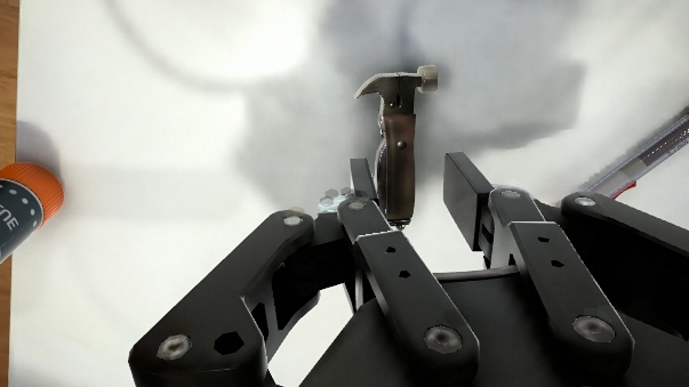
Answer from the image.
Centering the claw on the point at 410,153 means moving it 4 millimetres right and 6 millimetres up.
The distance from the fingertips to the hammer keychain at 399,209 is 22 millimetres.
In the tool frame, the point at 489,5's up/down displacement from the approach line is 63 millimetres up.
Before approaching the point at 158,137, the arm must first move 101 millimetres left and 11 millimetres up.
The lateral offset of the point at 489,5 from the gripper fingertips is 34 millimetres right.
The along-axis distance from the fingertips to the point at 489,5 works out to 24 millimetres.
